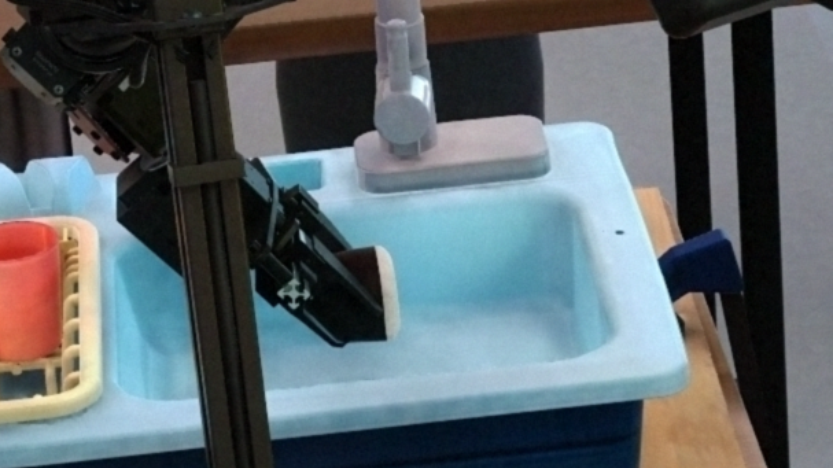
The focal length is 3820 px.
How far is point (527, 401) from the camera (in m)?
1.528
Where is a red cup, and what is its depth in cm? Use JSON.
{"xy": [10, 327], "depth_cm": 165.4}
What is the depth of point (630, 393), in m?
1.528
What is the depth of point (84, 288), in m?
1.632
